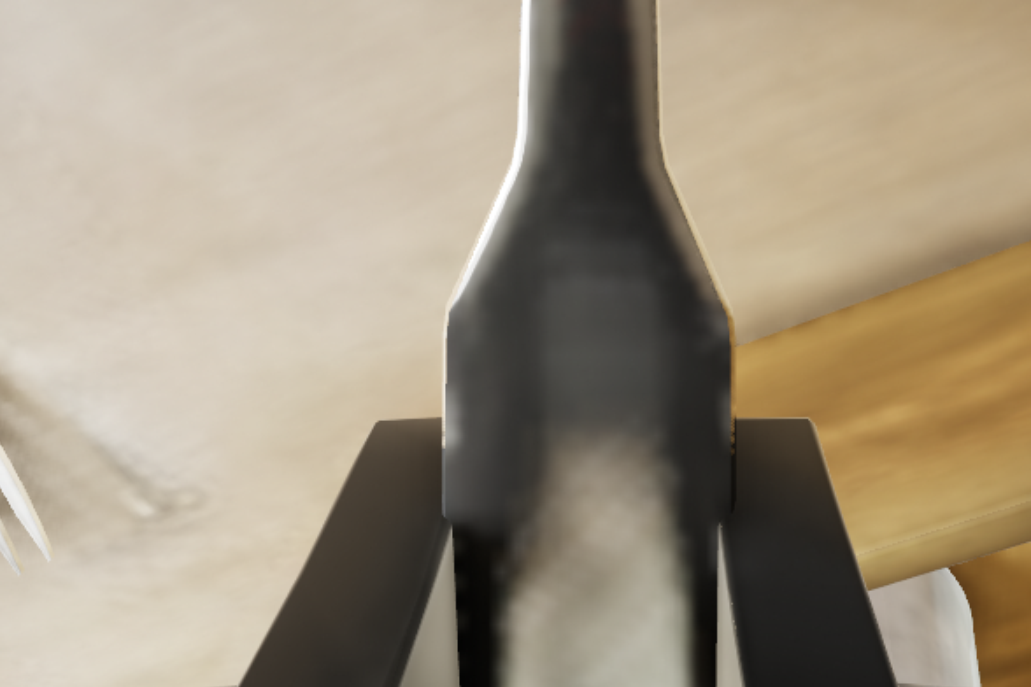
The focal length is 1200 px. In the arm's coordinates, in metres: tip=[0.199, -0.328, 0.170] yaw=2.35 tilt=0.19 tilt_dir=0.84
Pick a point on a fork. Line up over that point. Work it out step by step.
Fork: pixel (11, 481)
Where the gripper would land: (609, 77)
Error right in the picture ~ -0.094 m
Error up in the picture ~ -0.061 m
Picture right, in the arm's axes = (cos(yaw), sin(yaw)) = (cos(2.35), sin(2.35)) = (-0.703, 0.711)
Picture up, in the arm's axes = (-sin(yaw), cos(yaw)) = (-0.711, -0.703)
Move = error right * picture right + error up * picture up = -0.094 * (-0.703, 0.711) + (-0.061) * (-0.711, -0.703) = (0.109, -0.024) m
New position = tip + move = (0.199, -0.328) + (0.109, -0.024) = (0.308, -0.352) m
Distance to move = sqrt(0.109**2 + (-0.024)**2) = 0.112 m
Lined up to begin with (within 0.02 m)? 0.112 >= 0.02, so no
